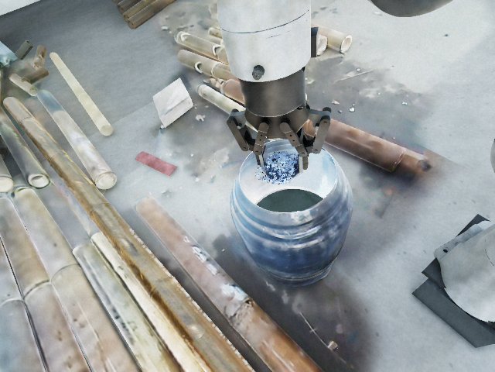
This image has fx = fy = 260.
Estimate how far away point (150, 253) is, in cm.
73.7
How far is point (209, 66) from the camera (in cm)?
130.1
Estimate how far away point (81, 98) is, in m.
1.370
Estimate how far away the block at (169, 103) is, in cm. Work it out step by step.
Real size: about 17.3 cm
Edge pixels: (157, 112), (187, 92)
Apparent size = sqrt((187 - 157)^2 + (112 - 92)^2) = 36 px
Depth = focal length * real size / apparent size = 260 * 17.3 / 36 = 124.9 cm
